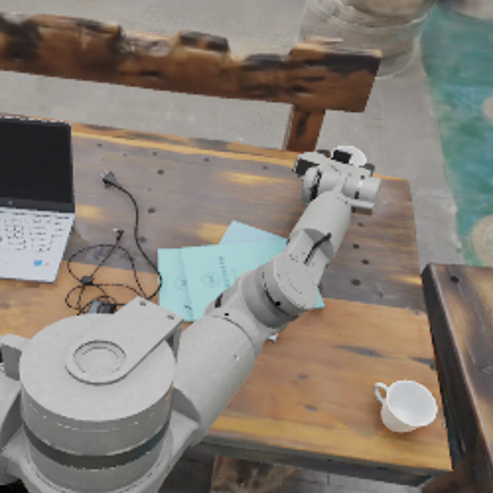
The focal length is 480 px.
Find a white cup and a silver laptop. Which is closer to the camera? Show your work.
White cup: at (403, 411), depth ≈ 94.1 cm
Silver laptop: at (6, 172), depth ≈ 115.6 cm
Depths: 94.1 < 115.6
Answer: white cup
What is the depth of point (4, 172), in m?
1.156
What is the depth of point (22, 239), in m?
1.142
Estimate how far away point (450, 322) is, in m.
1.466
